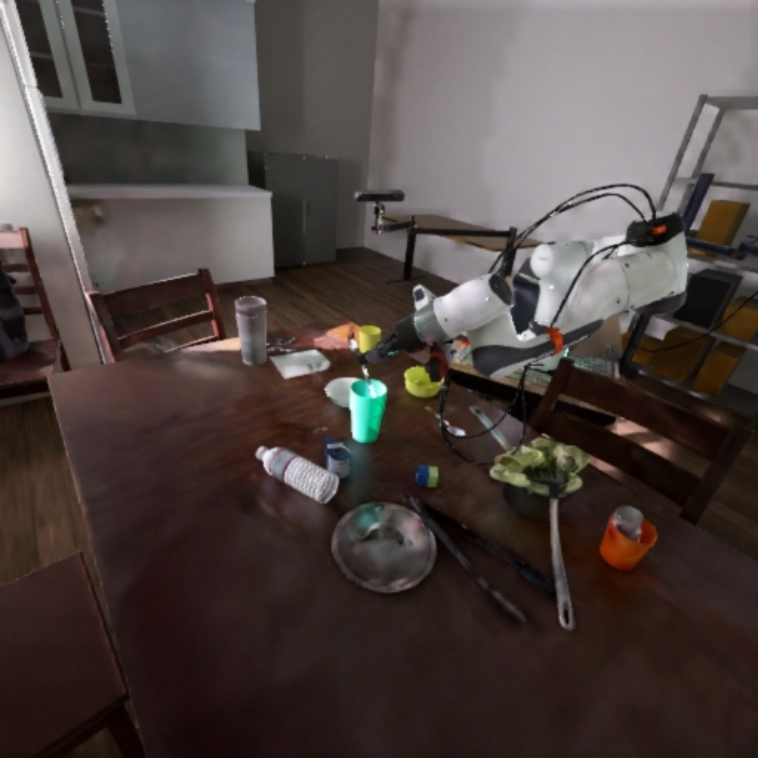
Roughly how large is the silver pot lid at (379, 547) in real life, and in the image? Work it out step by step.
True size ~ 19.4 cm
Edge pixels: (331, 547), (436, 547)
Apparent size = 436 - 331 = 105 px
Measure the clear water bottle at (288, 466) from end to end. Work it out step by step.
True size ~ 18.1 cm
Edge pixels: (263, 453), (335, 492)
Apparent size = sqrt((335 - 263)**2 + (492 - 453)**2) = 82 px
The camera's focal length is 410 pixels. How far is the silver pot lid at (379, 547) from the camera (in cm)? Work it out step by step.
Distance from the camera = focal length * true size / apparent size = 410 * 19.4 / 105 = 75.8 cm
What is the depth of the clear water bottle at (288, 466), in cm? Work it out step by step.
Distance from the camera = focal length * true size / apparent size = 410 * 18.1 / 82 = 90.5 cm
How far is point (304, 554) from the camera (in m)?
0.737
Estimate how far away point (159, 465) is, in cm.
89.7
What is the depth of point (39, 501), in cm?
171.1
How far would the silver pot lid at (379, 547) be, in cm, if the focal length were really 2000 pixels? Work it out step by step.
Distance from the camera = focal length * true size / apparent size = 2000 * 19.4 / 105 = 369.5 cm
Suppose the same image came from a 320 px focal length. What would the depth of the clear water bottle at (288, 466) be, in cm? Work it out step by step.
Distance from the camera = focal length * true size / apparent size = 320 * 18.1 / 82 = 70.6 cm
